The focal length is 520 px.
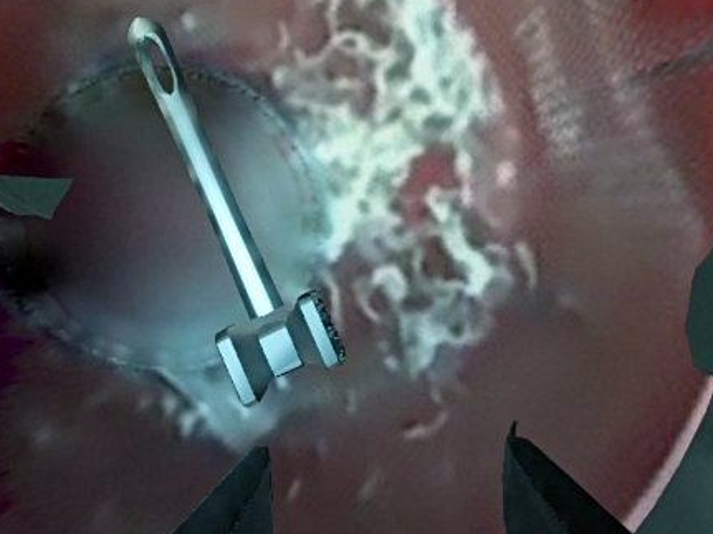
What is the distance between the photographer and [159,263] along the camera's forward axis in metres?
0.32

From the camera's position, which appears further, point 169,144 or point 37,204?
point 169,144

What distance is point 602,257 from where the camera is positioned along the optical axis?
260 millimetres

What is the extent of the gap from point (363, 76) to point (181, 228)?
14.8 cm

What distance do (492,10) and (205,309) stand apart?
0.802ft

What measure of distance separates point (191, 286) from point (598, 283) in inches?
9.26

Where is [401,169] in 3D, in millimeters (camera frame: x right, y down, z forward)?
(30, -65, 328)

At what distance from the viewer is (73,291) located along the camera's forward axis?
32.0 centimetres

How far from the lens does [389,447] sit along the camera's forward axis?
310 millimetres

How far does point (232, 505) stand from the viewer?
80 millimetres

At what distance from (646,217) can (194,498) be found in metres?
0.28

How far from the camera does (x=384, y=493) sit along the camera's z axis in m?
0.29

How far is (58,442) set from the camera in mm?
297

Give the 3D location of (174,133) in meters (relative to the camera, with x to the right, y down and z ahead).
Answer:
(-0.104, -0.080, 0.300)

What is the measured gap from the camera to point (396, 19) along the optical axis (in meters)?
0.31
